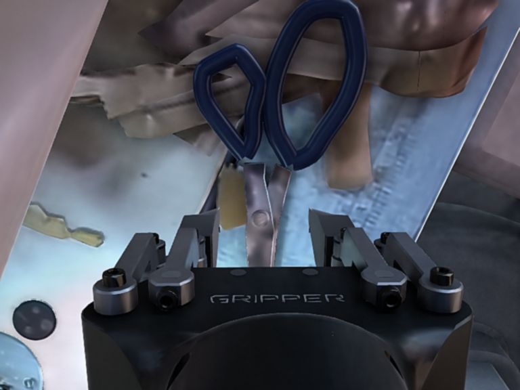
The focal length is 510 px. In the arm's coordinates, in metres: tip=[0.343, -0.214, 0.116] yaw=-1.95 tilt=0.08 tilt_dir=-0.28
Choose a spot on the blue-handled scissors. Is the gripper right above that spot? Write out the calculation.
Blue-handled scissors: pixel (271, 204)
Where the gripper would land: (261, 198)
Offset right in the image ≈ 0.006 m
Offset up in the image ≈ -0.004 m
Image right, in the arm's axes = (cos(yaw), sin(yaw)) = (cos(-1.95), sin(-1.95)) = (-0.370, -0.929)
Image up, in the arm's axes = (-sin(yaw), cos(yaw)) = (0.929, -0.370)
Move = offset right · image right + offset up · image up = 0.006 · (-0.370, -0.929) + (-0.004) · (0.929, -0.370) = (-0.006, -0.004) m
New position = tip + move = (0.343, -0.214) + (-0.006, -0.004) = (0.337, -0.218) m
Length of the move = √((-0.006)² + (-0.004)²) = 0.007 m
Lined up (within 0.02 m)? 0.007 < 0.02, so yes
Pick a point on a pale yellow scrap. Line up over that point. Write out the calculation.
Pale yellow scrap: pixel (45, 226)
Where the gripper would land: (261, 198)
Offset right in the image ≈ -0.120 m
Offset up in the image ≈ -0.020 m
Image right, in the arm's axes = (cos(yaw), sin(yaw)) = (cos(-1.95), sin(-1.95)) = (-0.370, -0.929)
Image up, in the arm's axes = (-sin(yaw), cos(yaw)) = (0.929, -0.370)
Move = offset right · image right + offset up · image up = -0.120 · (-0.370, -0.929) + (-0.020) · (0.929, -0.370) = (0.026, 0.119) m
New position = tip + move = (0.343, -0.214) + (0.026, 0.119) = (0.369, -0.095) m
Length of the move = √(0.026² + 0.119²) = 0.122 m
Already lined up (within 0.02 m)? 0.122 ≥ 0.02, so no
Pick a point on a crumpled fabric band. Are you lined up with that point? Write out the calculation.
Crumpled fabric band: pixel (152, 87)
Where the gripper would land: (261, 198)
Offset right in the image ≈ -0.055 m
Offset up in the image ≈ 0.057 m
Image right, in the arm's axes = (cos(yaw), sin(yaw)) = (cos(-1.95), sin(-1.95)) = (-0.370, -0.929)
Image up, in the arm's axes = (-sin(yaw), cos(yaw)) = (0.929, -0.370)
Move = offset right · image right + offset up · image up = -0.055 · (-0.370, -0.929) + 0.057 · (0.929, -0.370) = (0.073, 0.030) m
New position = tip + move = (0.343, -0.214) + (0.073, 0.030) = (0.416, -0.184) m
Length of the move = √(0.073² + 0.030²) = 0.079 m
Lined up (within 0.02 m)? 0.079 ≥ 0.02, so no
